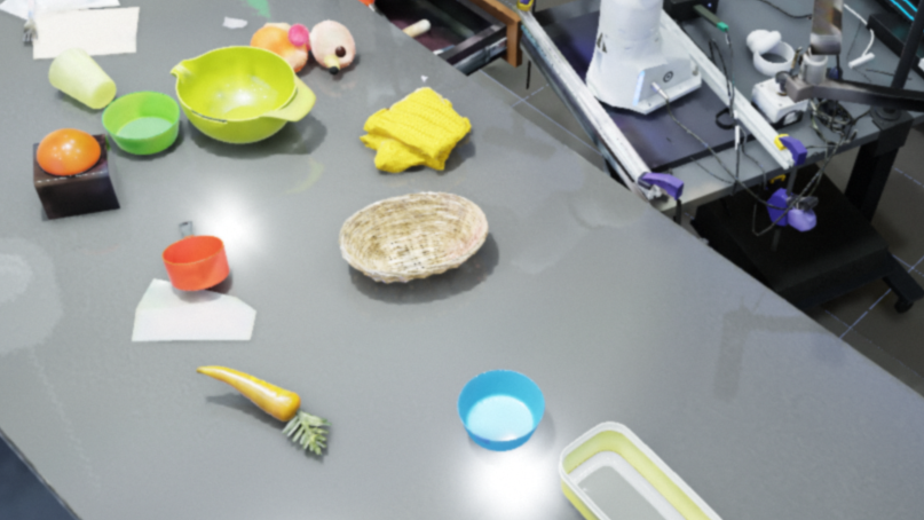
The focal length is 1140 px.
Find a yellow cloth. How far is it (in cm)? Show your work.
Position in the image: (407, 123)
Opposite edges: (374, 161), (456, 113)
Span in the image = sqrt((456 - 374)^2 + (161 - 113)^2) = 95 px
True span: about 15.7 cm
Depth = focal length * true span / span in the image = 1140 * 15.7 / 95 = 188.4 cm
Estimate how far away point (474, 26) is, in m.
2.319
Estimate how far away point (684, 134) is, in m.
2.122
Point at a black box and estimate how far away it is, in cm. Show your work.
Position in the image: (70, 166)
Opposite edges: (68, 128), (81, 215)
Span in the image = sqrt((81 - 68)^2 + (215 - 128)^2) = 88 px
True span: about 13.4 cm
Depth = focal length * true span / span in the image = 1140 * 13.4 / 88 = 173.6 cm
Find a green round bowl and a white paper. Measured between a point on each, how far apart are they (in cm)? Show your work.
Green round bowl: pixel (159, 128), depth: about 189.3 cm
White paper: pixel (190, 315), depth: about 165.8 cm
Offset in the image plane: about 34.0 cm
Depth offset = 189.3 - 165.8 = 23.5 cm
Distance = sqrt(offset in the image plane^2 + depth offset^2) = sqrt(34.0^2 + 23.5^2) = 41.3 cm
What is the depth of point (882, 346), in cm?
294.5
